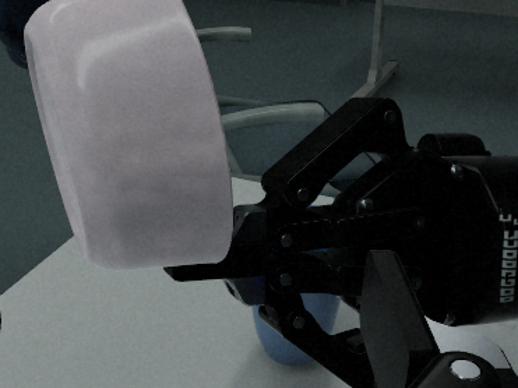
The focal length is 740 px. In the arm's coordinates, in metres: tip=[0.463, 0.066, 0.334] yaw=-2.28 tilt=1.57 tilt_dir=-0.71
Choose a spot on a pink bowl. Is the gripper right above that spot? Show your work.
Pink bowl: pixel (136, 120)
Spot straight below the gripper: below the image
Error right in the image ≈ -0.015 m
Error up in the image ≈ 0.059 m
Image right, in the arm's axes = (cos(yaw), sin(yaw)) = (cos(-2.28), sin(-2.28)) = (-0.651, -0.759)
Image up, in the arm's axes = (-sin(yaw), cos(yaw)) = (0.759, -0.651)
Move = error right × image right + error up × image up = -0.015 × (-0.651, -0.759) + 0.059 × (0.759, -0.651) = (0.055, -0.027) m
New position = tip + move = (0.463, 0.066) + (0.055, -0.027) = (0.518, 0.039) m
Length of the move = √(0.055² + (-0.027)²) = 0.061 m
Lined up (within 0.02 m)? 0.061 ≥ 0.02, so no
